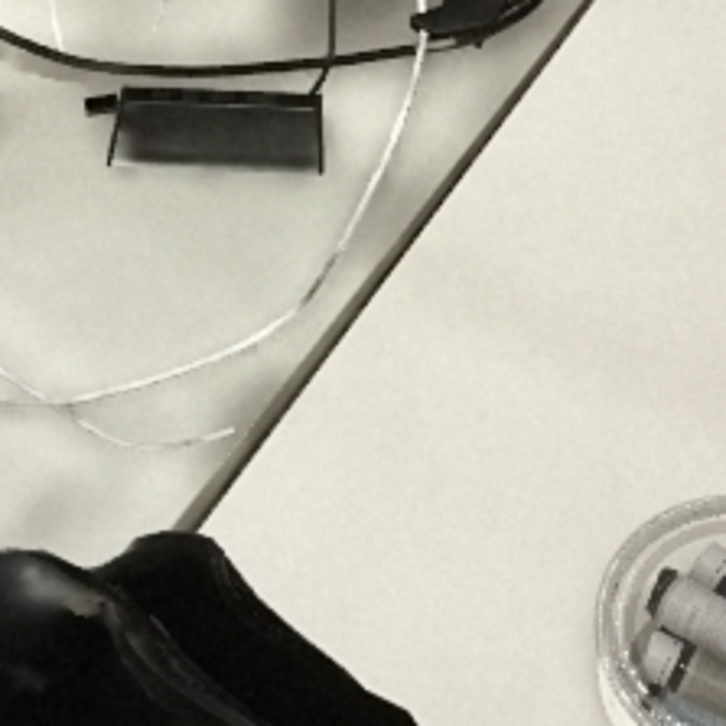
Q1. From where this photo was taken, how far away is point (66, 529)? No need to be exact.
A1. 116 centimetres

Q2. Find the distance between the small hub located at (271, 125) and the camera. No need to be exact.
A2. 121 centimetres

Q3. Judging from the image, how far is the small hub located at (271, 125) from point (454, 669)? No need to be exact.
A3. 28 centimetres

